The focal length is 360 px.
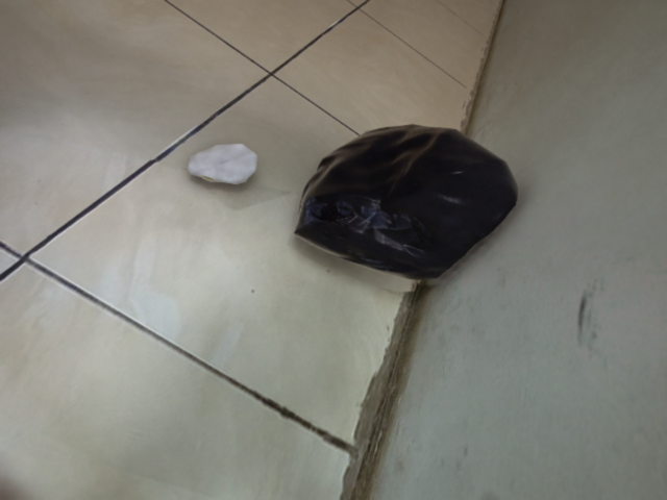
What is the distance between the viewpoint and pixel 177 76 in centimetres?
46.1

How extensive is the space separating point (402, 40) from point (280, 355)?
780 mm

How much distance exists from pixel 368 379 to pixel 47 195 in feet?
1.112

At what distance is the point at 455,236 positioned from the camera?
35.0 centimetres

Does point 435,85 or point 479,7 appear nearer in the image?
point 435,85

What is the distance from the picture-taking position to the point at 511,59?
27.94 inches

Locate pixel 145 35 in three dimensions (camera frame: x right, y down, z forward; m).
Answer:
(-0.246, -0.280, 0.474)

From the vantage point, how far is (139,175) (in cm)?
36.6

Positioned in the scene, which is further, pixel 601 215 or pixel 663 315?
pixel 601 215

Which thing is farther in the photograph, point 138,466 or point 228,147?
point 228,147

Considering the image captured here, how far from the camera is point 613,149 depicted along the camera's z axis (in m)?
0.263

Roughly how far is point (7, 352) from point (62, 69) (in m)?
0.309

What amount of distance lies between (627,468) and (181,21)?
65.3 cm

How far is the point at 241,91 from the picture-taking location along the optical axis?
0.498m

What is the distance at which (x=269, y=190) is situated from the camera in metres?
0.429

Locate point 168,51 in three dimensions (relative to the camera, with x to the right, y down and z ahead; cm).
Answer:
(-21.8, -26.2, 47.7)

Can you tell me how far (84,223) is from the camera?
1.050 feet
